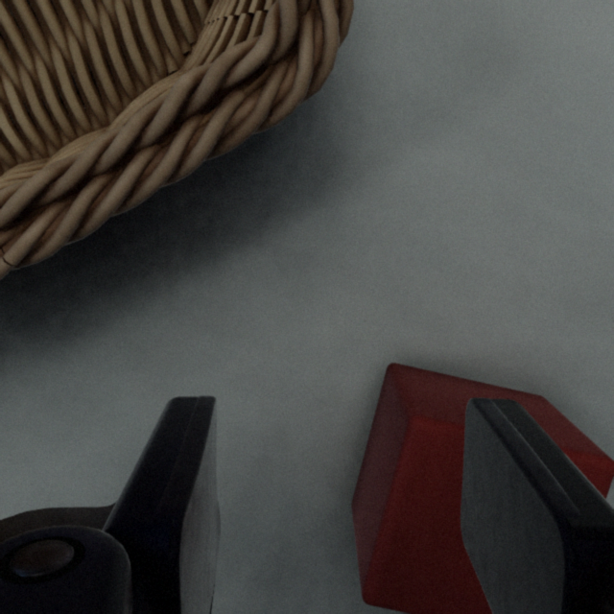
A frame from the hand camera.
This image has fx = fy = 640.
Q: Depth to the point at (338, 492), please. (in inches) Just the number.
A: 8.0
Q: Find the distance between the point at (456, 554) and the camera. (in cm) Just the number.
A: 15.2
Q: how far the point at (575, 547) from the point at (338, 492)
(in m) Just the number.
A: 0.155
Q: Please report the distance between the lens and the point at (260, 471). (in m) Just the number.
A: 0.202
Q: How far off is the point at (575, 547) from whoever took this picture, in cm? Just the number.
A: 5.4
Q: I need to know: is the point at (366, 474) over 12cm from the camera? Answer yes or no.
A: yes
